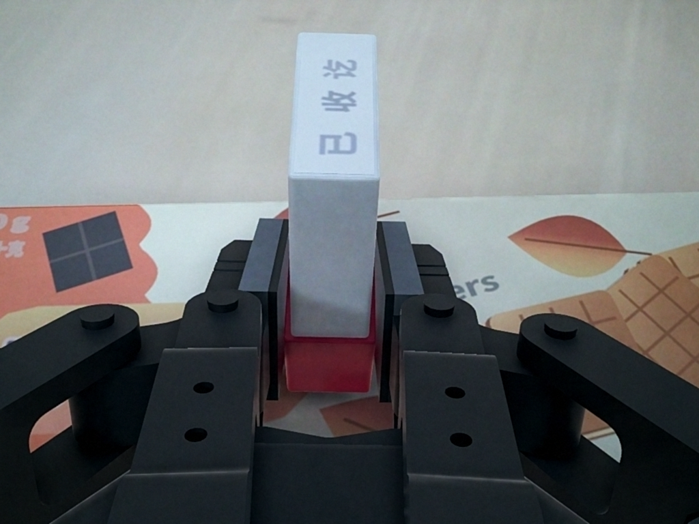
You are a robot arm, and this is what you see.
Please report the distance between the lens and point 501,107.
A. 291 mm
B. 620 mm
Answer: A
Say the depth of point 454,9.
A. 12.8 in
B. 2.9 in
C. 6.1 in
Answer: A
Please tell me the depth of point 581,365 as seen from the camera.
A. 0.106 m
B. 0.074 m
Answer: A
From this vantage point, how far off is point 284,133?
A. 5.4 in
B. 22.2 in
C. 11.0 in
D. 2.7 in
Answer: C
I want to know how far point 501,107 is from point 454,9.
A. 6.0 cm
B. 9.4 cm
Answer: A
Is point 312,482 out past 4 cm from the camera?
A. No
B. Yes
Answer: B
